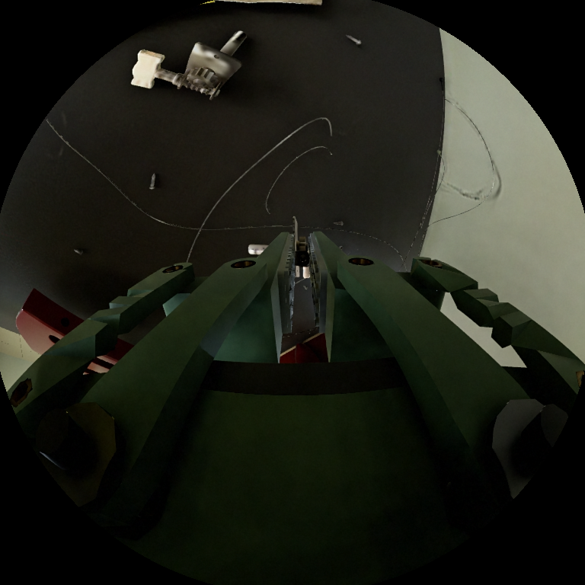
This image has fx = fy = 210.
What's the range from the camera to the tuning peg at 215,68?
A: 0.084 m
B: 0.011 m
C: 0.022 m
D: 0.043 m
=> D
What's the range from the camera to the spot at pixel 446,173?
A: 0.105 m
B: 0.156 m
=> B
What's the range from the camera to the spot at pixel 343,200?
A: 0.553 m
B: 0.165 m
C: 1.013 m
D: 0.302 m
=> B
What's the range from the camera to the spot at pixel 362,312?
A: 0.083 m
B: 0.046 m
=> B
